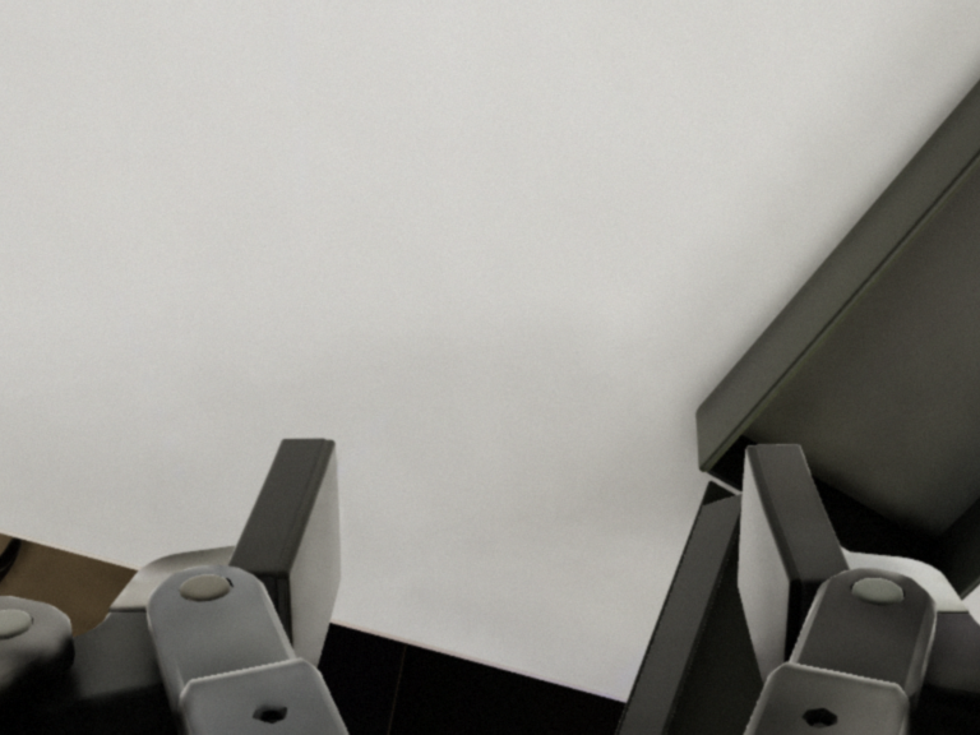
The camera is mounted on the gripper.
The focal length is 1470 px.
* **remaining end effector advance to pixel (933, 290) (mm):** 237
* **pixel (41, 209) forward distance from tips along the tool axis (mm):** 252
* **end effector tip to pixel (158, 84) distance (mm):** 265
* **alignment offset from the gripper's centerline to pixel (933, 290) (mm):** right: 119 and down: 48
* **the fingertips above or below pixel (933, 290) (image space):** below
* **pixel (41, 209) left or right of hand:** left
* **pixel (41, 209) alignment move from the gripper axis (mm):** left: 148 and down: 28
